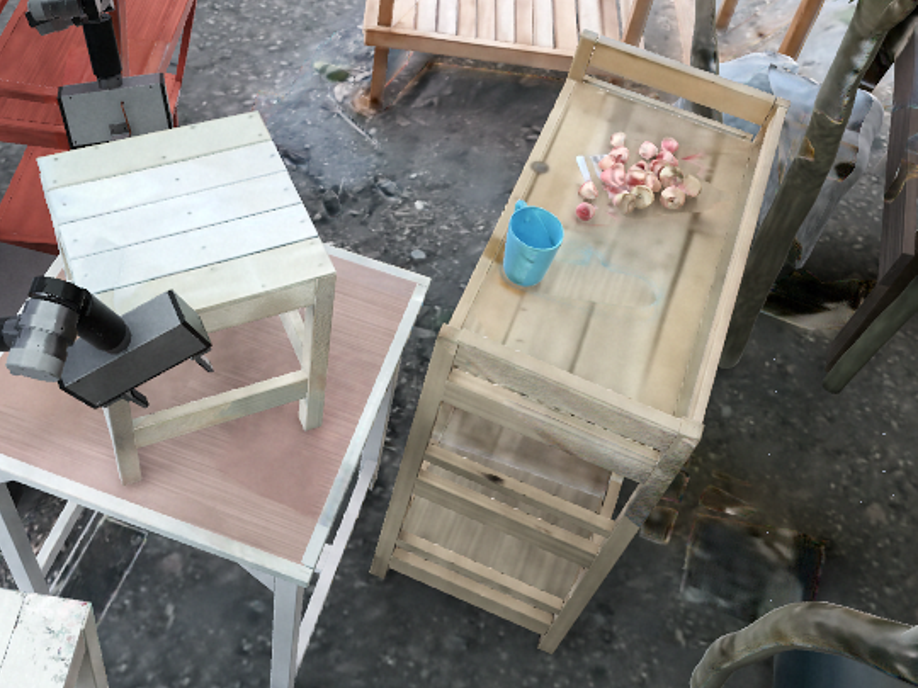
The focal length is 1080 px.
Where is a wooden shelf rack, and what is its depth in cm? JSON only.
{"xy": [606, 318], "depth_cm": 176.7}
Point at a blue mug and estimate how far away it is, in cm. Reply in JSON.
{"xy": [534, 228], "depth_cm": 177.8}
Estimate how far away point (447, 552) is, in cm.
211.4
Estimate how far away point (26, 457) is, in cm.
160.2
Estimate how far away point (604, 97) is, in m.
2.095
